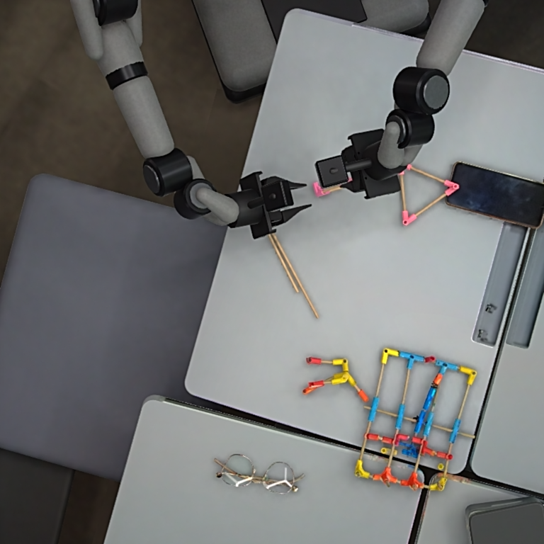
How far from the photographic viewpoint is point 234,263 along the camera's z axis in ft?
5.738

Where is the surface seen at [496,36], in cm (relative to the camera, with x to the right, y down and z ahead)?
(51.6, -54.0, 233.8)

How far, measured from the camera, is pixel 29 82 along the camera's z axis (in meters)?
2.409

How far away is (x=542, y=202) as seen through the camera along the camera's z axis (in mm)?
1707

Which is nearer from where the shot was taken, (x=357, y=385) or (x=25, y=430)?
(x=357, y=385)

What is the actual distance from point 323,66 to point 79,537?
1.287 meters

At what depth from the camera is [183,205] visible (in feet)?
5.197

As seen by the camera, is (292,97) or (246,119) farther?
(246,119)

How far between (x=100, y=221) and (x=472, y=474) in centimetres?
103.6

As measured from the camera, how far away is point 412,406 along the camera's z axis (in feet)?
5.665

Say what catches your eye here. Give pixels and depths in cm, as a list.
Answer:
- black phone [504, 190]: 171.1 cm
- eyeglasses [241, 476]: 172.6 cm

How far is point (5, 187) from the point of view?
7.906 ft

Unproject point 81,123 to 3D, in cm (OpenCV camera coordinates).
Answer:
(-44.7, -34.9, 239.9)

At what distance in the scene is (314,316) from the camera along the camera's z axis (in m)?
1.739

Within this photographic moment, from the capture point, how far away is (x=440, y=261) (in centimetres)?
172.6

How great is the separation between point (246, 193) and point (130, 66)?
0.267 metres

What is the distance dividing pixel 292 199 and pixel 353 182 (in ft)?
0.327

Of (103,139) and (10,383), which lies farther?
(103,139)
